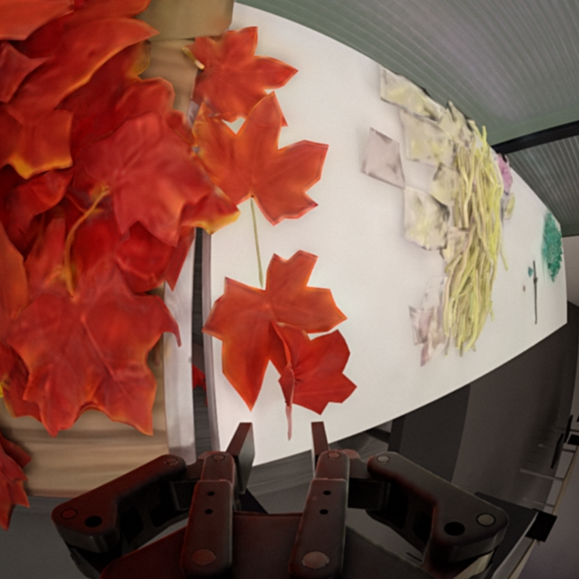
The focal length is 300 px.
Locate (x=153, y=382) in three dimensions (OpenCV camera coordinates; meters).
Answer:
(-0.087, 0.058, 0.173)

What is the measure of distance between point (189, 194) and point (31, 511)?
1202 mm

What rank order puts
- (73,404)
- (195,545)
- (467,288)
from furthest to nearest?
(467,288), (73,404), (195,545)

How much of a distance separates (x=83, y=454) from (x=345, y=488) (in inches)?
7.34

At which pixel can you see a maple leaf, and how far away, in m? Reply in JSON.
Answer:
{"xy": [300, 378], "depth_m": 0.234}

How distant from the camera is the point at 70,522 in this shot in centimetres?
5.1

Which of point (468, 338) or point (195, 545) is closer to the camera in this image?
point (195, 545)

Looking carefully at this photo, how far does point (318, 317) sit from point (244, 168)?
139mm

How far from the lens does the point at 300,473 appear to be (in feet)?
3.583

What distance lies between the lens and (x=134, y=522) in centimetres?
7.7

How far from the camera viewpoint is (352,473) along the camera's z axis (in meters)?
0.097

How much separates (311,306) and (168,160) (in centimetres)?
16.2

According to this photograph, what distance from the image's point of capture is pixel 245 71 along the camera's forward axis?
0.232m

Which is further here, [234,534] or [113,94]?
[113,94]

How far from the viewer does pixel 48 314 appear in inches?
5.27

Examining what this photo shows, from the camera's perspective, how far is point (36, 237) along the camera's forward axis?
0.463ft

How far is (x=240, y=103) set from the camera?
0.749 feet

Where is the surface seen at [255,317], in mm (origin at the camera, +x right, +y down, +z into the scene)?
(-26, 21, 228)
